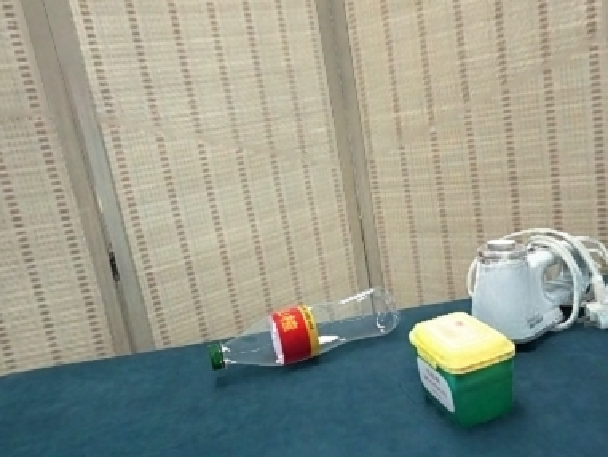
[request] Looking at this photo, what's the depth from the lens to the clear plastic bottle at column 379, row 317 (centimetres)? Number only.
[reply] 62.7
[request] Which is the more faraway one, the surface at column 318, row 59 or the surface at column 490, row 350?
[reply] surface at column 318, row 59
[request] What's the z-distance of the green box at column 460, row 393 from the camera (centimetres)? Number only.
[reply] 44.1
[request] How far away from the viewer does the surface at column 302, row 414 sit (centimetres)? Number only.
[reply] 51.9
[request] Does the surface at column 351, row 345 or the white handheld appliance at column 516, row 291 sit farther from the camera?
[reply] surface at column 351, row 345
